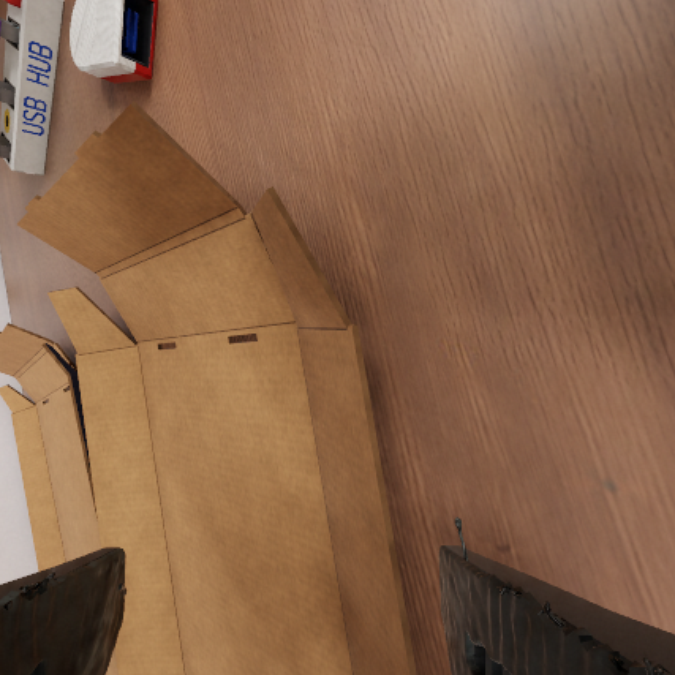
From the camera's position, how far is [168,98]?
19.9 centimetres

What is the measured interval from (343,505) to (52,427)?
1.440ft

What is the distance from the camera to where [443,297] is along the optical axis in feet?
0.437

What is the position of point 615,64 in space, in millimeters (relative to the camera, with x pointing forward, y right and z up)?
(93, 77, 78)

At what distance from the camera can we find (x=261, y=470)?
205mm

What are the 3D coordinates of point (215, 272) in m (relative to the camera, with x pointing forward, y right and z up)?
(0.178, -0.068, 0.038)

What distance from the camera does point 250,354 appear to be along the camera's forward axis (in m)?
0.194

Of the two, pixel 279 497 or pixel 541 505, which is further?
pixel 279 497

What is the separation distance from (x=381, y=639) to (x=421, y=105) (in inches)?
7.99

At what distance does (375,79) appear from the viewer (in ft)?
0.419

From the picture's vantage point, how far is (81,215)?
0.569ft

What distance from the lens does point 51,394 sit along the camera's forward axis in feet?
1.325

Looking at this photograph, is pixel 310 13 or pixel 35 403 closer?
pixel 310 13

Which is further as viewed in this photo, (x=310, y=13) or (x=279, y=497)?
(x=279, y=497)

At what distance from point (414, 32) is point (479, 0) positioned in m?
0.022

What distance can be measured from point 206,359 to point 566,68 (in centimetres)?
21.6

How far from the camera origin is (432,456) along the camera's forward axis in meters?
0.150
